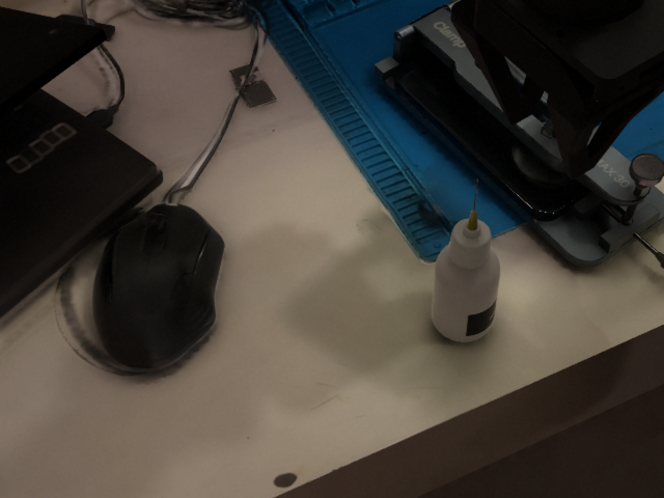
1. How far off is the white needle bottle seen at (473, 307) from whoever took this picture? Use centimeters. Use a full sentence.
In this image, the depth of the white needle bottle seen at (473, 307) is roughly 69.6 cm.
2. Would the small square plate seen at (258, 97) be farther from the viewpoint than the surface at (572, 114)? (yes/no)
Yes
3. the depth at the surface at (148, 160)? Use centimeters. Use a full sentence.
The distance from the camera to the surface at (148, 160) is 78.2 cm.
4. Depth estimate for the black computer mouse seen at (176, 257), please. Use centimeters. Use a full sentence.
The z-distance from the camera to the black computer mouse seen at (176, 257) is 72.6 cm.
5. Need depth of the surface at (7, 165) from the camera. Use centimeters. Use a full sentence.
The image puts the surface at (7, 165) at a depth of 78.2 cm.
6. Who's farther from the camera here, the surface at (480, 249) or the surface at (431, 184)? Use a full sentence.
Looking at the surface at (480, 249) and the surface at (431, 184), the one further back is the surface at (431, 184).
